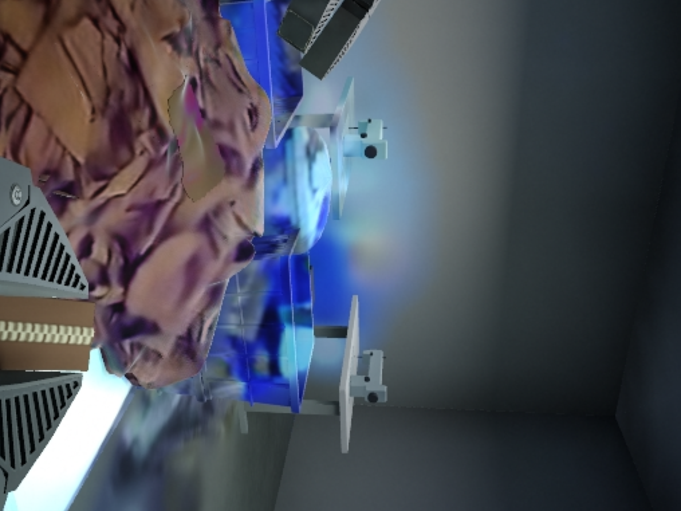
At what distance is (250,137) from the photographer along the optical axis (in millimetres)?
858

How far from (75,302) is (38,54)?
1.401 feet

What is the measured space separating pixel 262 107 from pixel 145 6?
22.8cm

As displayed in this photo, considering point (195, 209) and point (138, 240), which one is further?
point (195, 209)

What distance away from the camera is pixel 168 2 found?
0.724 metres

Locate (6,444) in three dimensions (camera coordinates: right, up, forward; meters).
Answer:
(-0.078, -0.044, 0.154)

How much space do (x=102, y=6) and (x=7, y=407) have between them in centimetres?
55.5

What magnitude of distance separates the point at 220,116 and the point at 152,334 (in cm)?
28.2

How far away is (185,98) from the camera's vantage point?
30.02 inches

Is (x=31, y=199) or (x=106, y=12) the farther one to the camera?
(x=106, y=12)

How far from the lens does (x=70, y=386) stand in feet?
0.622

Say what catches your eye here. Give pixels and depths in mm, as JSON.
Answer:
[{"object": "crumpled brown fabric", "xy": [199, 171], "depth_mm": 766}]

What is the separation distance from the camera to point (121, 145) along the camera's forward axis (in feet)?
2.052

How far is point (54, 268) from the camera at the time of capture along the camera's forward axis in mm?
179

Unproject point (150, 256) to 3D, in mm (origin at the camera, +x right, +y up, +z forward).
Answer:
(-207, -2, 730)

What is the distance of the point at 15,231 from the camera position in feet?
0.521

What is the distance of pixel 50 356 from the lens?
0.693 feet

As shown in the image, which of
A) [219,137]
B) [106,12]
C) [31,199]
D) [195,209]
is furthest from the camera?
[219,137]
